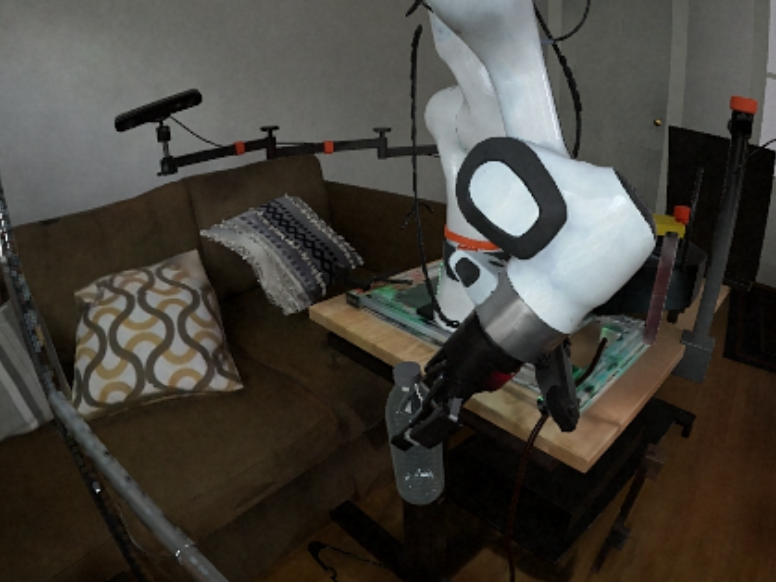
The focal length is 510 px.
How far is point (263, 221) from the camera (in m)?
1.602
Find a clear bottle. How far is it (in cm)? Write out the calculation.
Pixel: (421, 482)
Edges: (394, 475), (444, 473)
Apparent span = sqrt((444 - 394)^2 + (475 - 473)^2) = 50 px
Actual span: about 6.0 cm
Depth = focal length * actual span / apparent span = 510 * 6.0 / 50 = 61.2 cm
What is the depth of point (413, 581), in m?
1.101
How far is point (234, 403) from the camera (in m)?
1.162
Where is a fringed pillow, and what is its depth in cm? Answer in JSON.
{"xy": [293, 247], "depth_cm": 154.5}
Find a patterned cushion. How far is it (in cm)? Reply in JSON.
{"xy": [130, 334], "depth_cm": 109.9}
